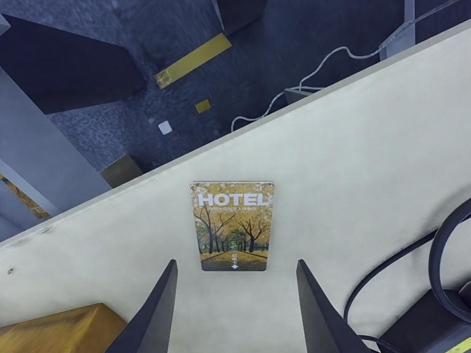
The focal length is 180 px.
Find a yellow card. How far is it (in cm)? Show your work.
Pixel: (232, 228)
Edges: (195, 226), (271, 226)
Apparent size = 271 - 195 = 76 px
Actual size ≈ 5.4 cm
Depth = focal length × actual size / apparent size = 180 × 5.4 / 76 = 12.8 cm
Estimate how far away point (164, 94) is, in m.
0.77
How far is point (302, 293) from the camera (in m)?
0.11
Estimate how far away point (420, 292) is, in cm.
17.0
